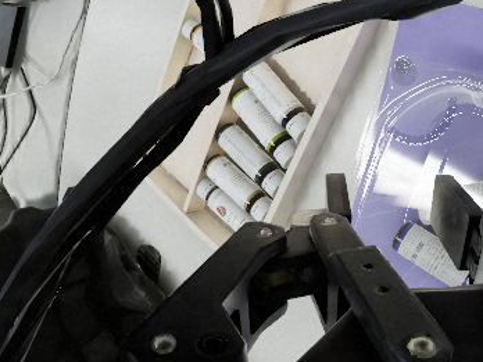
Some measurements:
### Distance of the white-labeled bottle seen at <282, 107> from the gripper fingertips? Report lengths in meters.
0.178 metres

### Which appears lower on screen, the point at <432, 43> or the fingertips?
the fingertips

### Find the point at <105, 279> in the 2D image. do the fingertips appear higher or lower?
higher

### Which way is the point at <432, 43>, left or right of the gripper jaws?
right

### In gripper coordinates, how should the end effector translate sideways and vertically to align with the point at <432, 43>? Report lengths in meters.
0.056 metres to the right; 0.049 metres up

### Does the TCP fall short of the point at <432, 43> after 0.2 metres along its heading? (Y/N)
N

